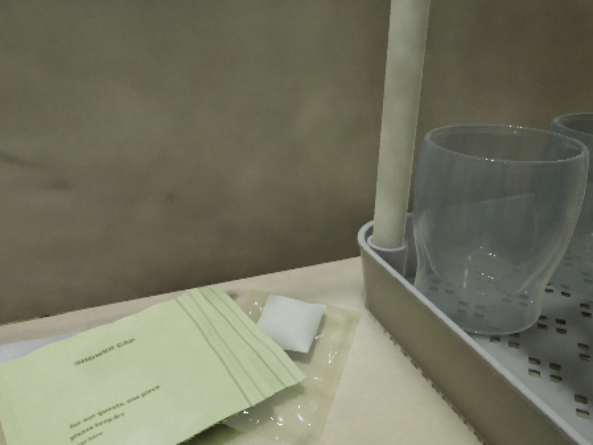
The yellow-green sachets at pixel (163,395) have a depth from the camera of 6.7 inches.
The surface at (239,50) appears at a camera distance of 8.8 inches.
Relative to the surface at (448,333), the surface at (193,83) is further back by 1.9 inches.
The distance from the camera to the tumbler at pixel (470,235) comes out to 7.8 inches.
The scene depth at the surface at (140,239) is 9.5 inches.
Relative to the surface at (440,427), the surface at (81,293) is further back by 2.5 inches.
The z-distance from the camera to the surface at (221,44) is 8.6 inches.
